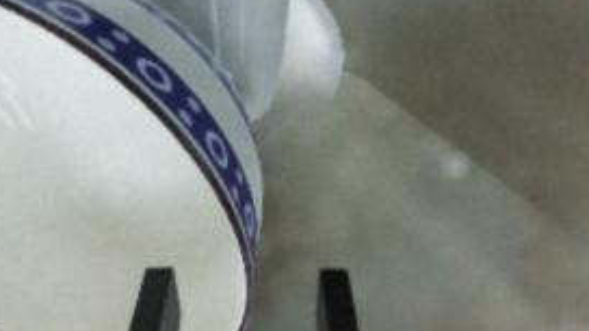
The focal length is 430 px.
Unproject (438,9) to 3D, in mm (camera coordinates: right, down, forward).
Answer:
(41, -47, 120)

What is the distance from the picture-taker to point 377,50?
20.4 centimetres

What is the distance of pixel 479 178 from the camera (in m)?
0.166

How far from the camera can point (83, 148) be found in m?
0.191

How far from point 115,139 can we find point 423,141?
0.444 ft

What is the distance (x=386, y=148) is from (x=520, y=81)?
96mm

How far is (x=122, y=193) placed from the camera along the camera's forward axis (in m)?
0.202

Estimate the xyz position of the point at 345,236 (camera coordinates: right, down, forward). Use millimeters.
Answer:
(21, 28, 205)

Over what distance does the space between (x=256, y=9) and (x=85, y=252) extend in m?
0.136

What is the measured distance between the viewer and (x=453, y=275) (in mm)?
168

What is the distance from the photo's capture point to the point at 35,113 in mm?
181

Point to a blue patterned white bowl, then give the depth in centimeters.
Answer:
(50, 124), 18.5 centimeters

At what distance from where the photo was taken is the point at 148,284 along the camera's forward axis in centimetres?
10.8

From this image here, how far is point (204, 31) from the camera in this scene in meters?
0.151

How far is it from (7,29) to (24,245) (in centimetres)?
9.7
